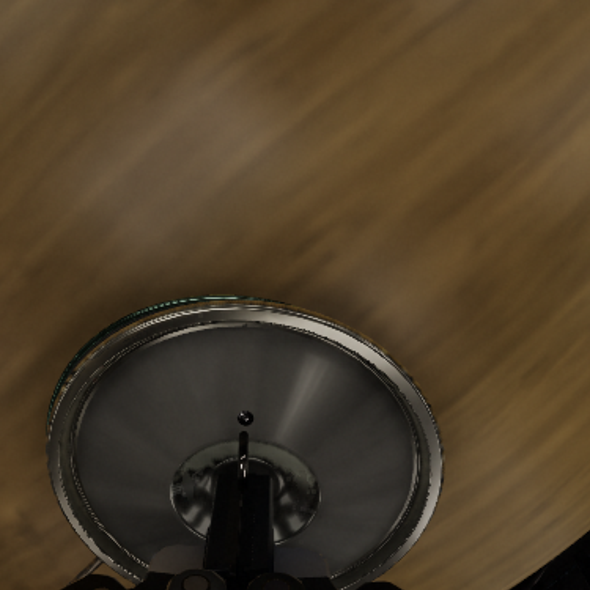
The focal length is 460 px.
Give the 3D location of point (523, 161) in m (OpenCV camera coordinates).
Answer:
(0.079, -0.044, 0.141)

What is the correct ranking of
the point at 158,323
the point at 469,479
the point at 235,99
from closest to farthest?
the point at 158,323
the point at 235,99
the point at 469,479

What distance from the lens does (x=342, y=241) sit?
144 mm

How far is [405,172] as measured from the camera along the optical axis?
13.9 centimetres

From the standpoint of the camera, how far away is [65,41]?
0.394ft

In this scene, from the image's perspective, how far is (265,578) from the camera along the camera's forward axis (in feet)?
0.27

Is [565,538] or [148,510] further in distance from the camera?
[565,538]

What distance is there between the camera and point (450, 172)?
14.0 centimetres

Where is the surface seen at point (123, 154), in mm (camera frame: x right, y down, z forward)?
(-54, -43, 132)

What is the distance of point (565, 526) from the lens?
0.627 ft

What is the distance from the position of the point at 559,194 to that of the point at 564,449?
0.11 m

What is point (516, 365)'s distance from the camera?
0.529 feet

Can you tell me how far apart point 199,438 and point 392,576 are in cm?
13.8

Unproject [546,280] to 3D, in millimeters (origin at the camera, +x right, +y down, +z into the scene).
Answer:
(93, -4, 153)

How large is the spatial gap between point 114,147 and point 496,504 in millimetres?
210

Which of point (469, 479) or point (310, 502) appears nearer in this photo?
point (310, 502)

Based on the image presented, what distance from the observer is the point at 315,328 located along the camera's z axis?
0.11 meters

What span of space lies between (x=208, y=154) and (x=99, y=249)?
4.7cm

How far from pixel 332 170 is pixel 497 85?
0.07 metres

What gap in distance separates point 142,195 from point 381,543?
141mm

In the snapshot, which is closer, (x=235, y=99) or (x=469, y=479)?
(x=235, y=99)

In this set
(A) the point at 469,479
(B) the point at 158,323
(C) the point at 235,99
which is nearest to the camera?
(B) the point at 158,323

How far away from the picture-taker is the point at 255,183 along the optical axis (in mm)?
137
